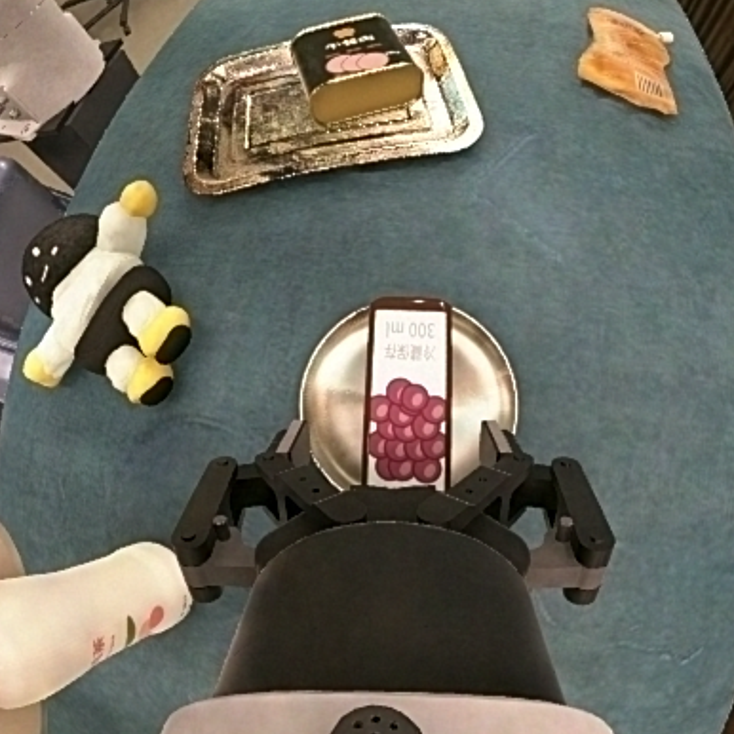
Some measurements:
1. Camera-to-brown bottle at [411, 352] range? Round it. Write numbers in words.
Twenty-four centimetres.
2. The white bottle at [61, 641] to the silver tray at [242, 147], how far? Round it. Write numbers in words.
Thirty-eight centimetres.
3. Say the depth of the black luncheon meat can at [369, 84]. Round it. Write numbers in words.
Thirty centimetres.
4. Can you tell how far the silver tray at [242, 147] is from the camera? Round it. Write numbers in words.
Thirty-four centimetres.
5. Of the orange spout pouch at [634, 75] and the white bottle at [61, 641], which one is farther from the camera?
The orange spout pouch.
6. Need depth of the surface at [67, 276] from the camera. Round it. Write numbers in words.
Twenty-six centimetres.
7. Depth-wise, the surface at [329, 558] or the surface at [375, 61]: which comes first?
The surface at [329, 558].
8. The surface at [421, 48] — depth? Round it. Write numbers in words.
Thirty-five centimetres.
